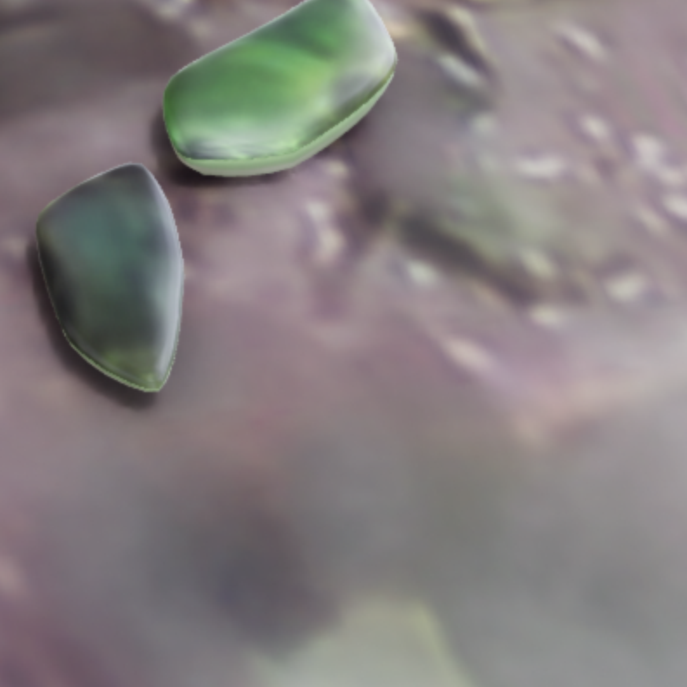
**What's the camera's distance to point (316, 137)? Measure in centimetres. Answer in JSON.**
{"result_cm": 53.6}

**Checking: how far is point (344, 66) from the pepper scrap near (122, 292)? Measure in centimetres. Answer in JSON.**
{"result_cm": 6.5}

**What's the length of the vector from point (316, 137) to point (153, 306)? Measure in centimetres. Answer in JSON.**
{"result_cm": 5.1}

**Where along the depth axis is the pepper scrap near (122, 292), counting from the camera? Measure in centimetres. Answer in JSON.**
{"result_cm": 50.3}

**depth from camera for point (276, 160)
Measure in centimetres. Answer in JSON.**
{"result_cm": 53.3}

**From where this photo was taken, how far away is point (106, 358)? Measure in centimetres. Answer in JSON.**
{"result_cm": 49.6}

